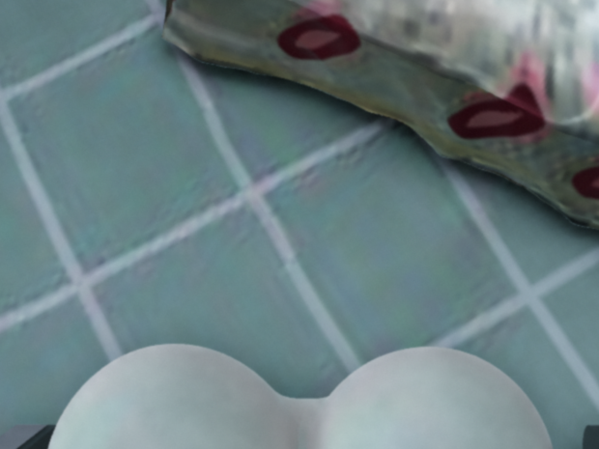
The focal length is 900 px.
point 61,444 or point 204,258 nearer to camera Pretty sure it's point 61,444.
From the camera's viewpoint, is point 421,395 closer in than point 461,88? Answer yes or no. Yes
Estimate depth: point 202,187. Looks like 0.190 m.
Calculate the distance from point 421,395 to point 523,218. Roughly 0.076 m in a straight line.
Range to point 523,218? About 0.183 m from the camera.
